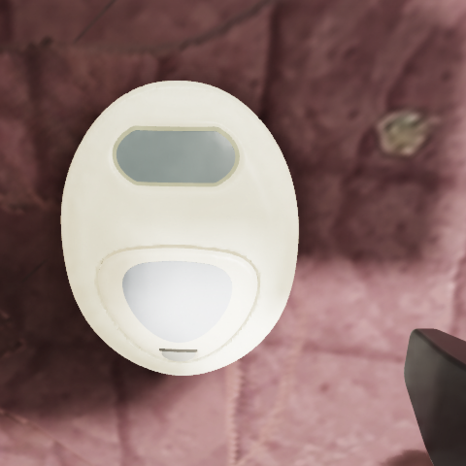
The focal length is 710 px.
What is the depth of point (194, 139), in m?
0.146
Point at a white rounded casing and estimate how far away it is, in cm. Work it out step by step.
Location: (205, 314)
Edges: (104, 302), (253, 302)
Apparent size = 253 - 104 = 149 px
Actual size: about 3.4 cm
Depth = focal length * actual size / apparent size = 710 * 3.4 / 149 = 16.2 cm
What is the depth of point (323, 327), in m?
0.187
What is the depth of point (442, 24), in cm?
14.9
